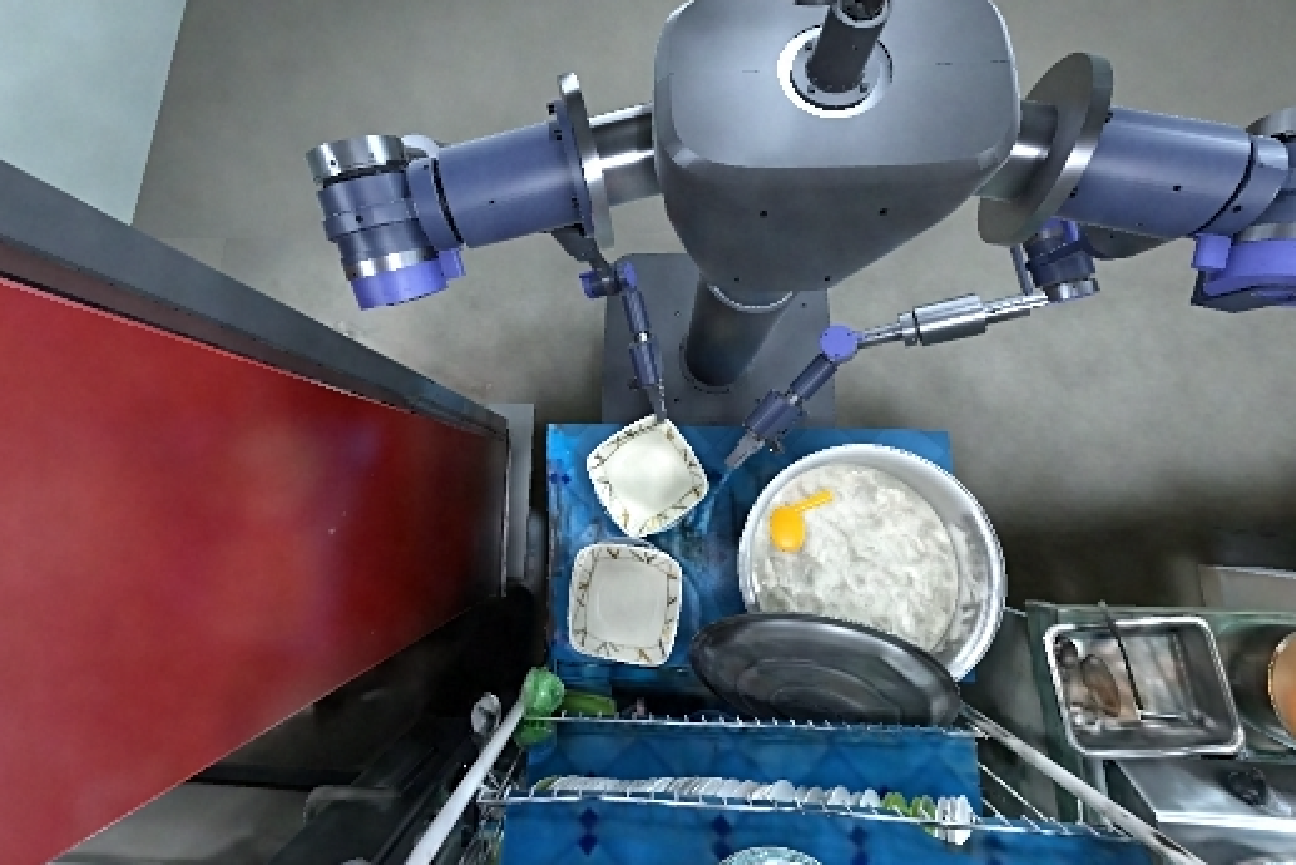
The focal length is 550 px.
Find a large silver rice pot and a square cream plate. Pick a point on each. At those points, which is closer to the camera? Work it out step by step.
Large silver rice pot: at (963, 633), depth: about 96.3 cm
Square cream plate: at (640, 477), depth: about 120.0 cm
Depths: 96.3 < 120.0
Closer to the camera: large silver rice pot
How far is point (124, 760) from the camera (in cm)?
48.7
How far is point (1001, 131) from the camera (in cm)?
43.0
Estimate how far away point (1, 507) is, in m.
0.395
